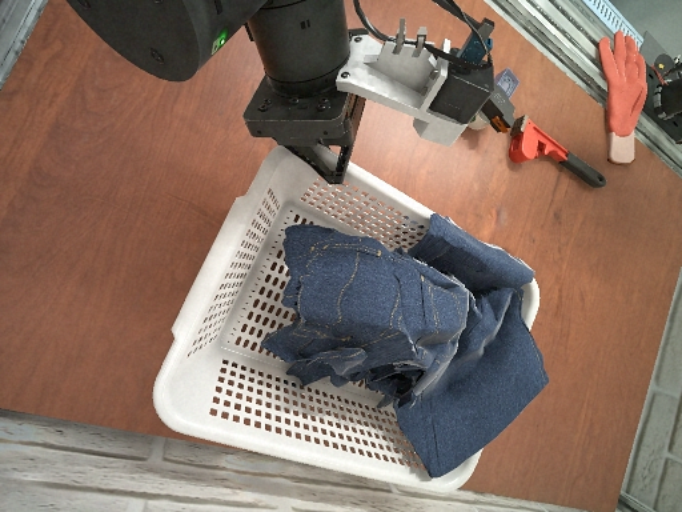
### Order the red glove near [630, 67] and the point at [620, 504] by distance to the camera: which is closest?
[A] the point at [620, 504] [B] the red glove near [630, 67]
B

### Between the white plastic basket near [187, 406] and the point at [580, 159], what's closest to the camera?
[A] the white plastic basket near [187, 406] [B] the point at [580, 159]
A

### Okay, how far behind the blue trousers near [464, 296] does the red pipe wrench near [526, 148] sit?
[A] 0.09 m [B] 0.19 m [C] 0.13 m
B

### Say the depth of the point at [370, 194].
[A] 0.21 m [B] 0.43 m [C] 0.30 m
C

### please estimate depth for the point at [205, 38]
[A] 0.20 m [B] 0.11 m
B

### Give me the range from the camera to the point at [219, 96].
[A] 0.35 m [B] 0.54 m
A

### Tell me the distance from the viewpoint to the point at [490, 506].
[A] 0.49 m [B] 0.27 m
A

